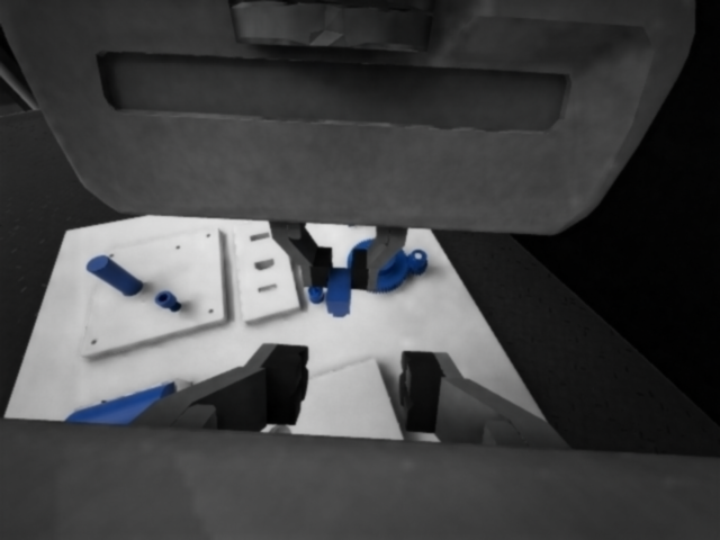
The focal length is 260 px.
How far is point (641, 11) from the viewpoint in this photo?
61mm

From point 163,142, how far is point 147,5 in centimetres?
3.6

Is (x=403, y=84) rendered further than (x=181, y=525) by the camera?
Yes

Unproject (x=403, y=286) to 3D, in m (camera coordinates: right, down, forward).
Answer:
(0.043, 0.016, 0.263)

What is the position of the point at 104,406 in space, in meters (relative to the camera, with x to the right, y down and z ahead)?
(-0.168, 0.090, 0.173)

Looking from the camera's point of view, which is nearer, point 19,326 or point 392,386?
point 392,386

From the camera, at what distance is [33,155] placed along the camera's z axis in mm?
360

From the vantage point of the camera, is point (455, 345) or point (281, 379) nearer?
point (281, 379)

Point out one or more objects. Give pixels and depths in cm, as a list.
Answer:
- blue peg (126, 279): 22.7 cm

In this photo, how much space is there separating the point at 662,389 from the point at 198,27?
1.221ft

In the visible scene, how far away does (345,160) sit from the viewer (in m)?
0.09

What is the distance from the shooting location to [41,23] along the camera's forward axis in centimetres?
7.2

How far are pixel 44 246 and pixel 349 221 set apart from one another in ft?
1.22

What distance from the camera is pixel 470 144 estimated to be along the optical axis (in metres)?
0.09

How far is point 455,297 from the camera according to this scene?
25.8 centimetres

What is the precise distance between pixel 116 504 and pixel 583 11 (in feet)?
0.39

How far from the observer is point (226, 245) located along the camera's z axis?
0.28 metres

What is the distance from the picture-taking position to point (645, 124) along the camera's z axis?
7.9 centimetres
